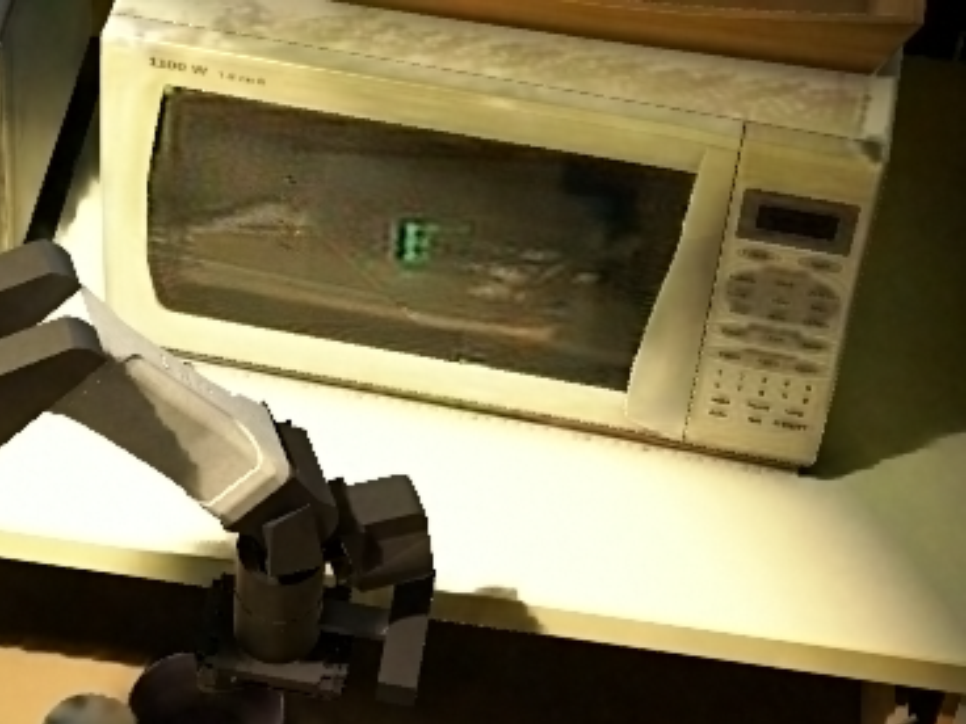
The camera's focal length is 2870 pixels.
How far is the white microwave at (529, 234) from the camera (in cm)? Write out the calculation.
True span ~ 52.2 cm
Edge pixels: (100, 199), (866, 262)
Apparent span = sqrt((866 - 100)**2 + (262 - 199)**2) = 769 px
Depth = focal length * true span / apparent span = 2870 * 52.2 / 769 = 194.8 cm
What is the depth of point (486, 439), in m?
2.075
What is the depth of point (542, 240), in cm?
193.1
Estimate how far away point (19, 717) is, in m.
2.172
